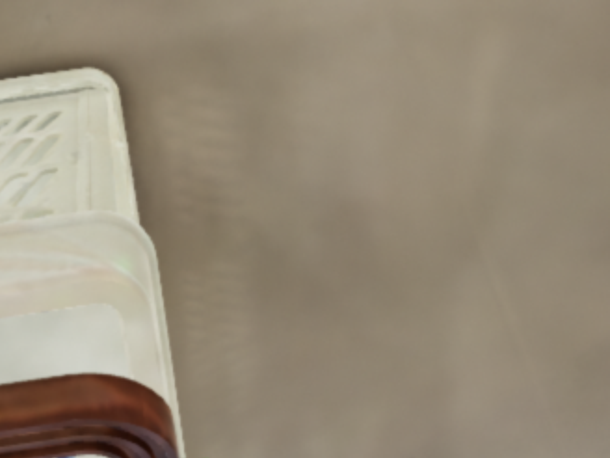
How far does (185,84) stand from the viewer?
0.332 m

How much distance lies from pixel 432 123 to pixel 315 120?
68 mm

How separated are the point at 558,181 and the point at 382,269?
114mm

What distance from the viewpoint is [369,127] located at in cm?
37.6

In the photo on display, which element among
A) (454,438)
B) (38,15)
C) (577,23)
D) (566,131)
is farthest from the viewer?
(454,438)

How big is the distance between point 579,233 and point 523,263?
3.7 cm

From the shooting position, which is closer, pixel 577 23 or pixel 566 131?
pixel 577 23

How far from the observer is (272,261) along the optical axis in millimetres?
400

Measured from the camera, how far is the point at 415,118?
1.254ft

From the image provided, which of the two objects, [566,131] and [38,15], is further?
[566,131]

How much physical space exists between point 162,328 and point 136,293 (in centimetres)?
4.2

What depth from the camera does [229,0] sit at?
320 mm

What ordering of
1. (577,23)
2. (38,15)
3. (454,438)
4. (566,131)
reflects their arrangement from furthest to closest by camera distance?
(454,438), (566,131), (577,23), (38,15)

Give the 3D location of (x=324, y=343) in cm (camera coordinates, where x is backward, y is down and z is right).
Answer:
(-44.3, 7.6, 1.0)

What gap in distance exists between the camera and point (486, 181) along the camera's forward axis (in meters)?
0.416

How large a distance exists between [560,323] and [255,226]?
0.765ft

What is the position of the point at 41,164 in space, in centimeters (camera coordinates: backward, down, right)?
(-23.3, -2.5, -10.0)

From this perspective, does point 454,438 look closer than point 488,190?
No

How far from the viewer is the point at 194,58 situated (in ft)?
1.074

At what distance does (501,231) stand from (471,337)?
8.2 centimetres

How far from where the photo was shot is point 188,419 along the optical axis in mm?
443

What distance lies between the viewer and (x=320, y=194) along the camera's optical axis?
388 mm

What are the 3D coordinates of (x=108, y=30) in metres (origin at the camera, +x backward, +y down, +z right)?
(-0.307, -0.098, -0.096)
